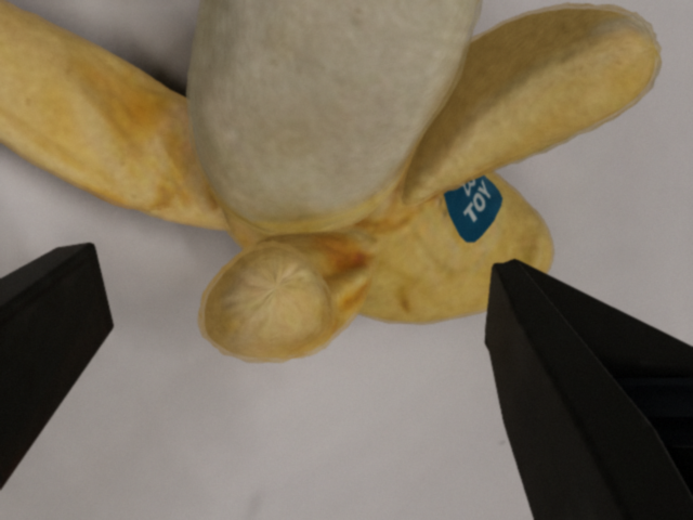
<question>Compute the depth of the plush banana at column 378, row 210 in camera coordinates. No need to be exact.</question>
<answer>I'd say 0.10 m.</answer>
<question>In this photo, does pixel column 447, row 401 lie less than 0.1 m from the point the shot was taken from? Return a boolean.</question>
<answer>false</answer>
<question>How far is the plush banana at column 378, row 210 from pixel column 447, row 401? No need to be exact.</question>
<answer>My estimate is 0.11 m.</answer>
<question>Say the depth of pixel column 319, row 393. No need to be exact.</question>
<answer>It's roughly 0.17 m from the lens.</answer>
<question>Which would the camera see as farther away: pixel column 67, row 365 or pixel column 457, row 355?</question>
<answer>I'd go with pixel column 457, row 355.</answer>
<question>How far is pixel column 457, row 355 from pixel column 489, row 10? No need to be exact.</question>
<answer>About 0.10 m, straight-line.</answer>
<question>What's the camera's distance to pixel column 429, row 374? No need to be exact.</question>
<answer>It's roughly 0.19 m from the lens.</answer>
